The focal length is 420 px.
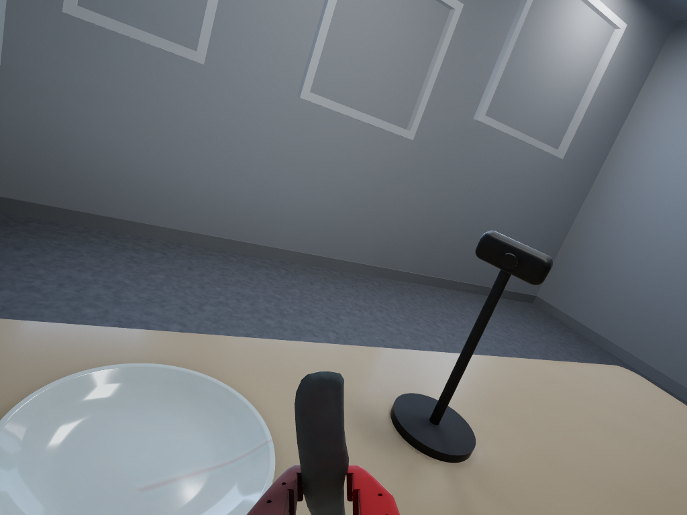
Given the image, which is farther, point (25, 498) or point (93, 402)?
point (93, 402)

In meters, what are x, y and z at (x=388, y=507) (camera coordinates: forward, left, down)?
(0.134, -0.014, 0.079)

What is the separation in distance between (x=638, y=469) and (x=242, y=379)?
53.0cm

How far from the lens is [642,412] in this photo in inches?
29.30

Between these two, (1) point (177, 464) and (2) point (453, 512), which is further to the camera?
(2) point (453, 512)

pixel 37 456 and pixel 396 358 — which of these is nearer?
pixel 37 456

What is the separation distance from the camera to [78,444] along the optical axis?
1.050 ft

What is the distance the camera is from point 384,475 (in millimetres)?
399

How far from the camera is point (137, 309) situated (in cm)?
188.2

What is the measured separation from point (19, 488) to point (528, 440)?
20.54 inches

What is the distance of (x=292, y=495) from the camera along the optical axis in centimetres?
14.4

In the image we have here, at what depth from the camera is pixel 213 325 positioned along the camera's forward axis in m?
1.964

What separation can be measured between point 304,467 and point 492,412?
1.631ft

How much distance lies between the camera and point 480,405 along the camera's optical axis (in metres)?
0.580

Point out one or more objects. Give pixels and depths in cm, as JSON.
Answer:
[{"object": "grey utensil", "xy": [316, 448], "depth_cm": 13.9}]

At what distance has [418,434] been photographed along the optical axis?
0.457 meters

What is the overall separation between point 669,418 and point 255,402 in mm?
765

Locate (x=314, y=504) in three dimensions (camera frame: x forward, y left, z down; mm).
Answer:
(164, 11, 95)
